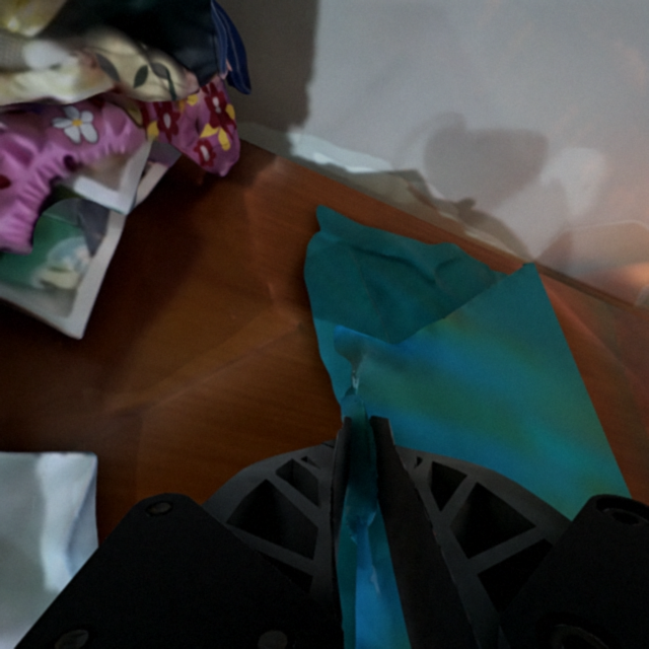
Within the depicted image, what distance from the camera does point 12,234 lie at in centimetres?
14.1

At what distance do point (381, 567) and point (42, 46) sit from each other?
0.596ft

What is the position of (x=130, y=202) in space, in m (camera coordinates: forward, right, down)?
(0.166, -0.074, -0.047)

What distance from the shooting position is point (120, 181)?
164mm

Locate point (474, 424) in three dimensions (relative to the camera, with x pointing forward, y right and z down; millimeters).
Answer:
(140, 48, 32)

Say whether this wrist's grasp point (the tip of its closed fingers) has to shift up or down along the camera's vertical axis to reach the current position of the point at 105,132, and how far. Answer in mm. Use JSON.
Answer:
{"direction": "up", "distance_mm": 100}

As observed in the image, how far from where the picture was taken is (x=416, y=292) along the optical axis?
10.43 inches

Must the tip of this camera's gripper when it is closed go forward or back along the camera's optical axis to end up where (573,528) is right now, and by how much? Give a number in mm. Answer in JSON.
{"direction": "back", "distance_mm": 72}

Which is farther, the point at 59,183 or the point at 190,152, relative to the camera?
the point at 190,152

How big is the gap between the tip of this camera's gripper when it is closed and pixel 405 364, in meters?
0.038

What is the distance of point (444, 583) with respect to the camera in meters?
0.052

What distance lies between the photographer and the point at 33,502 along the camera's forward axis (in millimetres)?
126

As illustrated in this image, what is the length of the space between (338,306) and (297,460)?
0.492ft

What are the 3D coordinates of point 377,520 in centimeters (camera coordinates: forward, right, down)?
(11.0, 1.3, 5.0)

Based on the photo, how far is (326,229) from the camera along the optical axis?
0.879 feet

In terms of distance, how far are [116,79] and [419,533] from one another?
17.0 cm

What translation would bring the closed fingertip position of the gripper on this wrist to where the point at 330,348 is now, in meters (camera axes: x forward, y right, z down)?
(0.095, -0.004, -0.018)

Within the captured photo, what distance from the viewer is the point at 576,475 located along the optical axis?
0.146 metres

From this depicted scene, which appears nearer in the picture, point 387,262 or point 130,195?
point 130,195

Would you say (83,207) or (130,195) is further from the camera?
(83,207)

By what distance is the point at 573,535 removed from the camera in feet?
0.151

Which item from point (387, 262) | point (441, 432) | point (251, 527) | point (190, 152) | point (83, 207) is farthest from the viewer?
point (387, 262)

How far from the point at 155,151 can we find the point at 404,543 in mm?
230

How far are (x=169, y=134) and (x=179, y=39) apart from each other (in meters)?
0.040

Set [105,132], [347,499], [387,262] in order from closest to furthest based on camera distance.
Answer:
[347,499] < [105,132] < [387,262]

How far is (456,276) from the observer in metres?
0.298

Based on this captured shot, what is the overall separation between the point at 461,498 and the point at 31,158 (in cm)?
16.5
